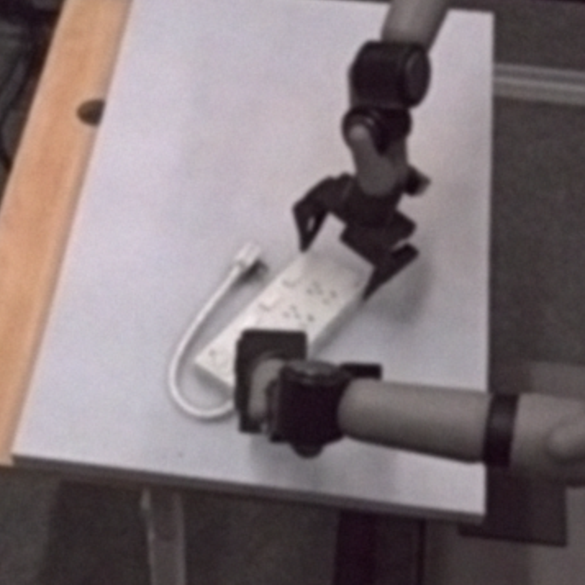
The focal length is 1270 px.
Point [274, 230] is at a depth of 1.53 metres.
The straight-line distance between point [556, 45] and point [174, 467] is 1.74 metres.
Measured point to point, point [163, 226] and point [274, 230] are 0.13 metres apart.
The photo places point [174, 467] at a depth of 1.31 metres.
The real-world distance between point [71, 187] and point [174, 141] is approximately 0.14 metres.
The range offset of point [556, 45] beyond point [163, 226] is 1.22 metres.
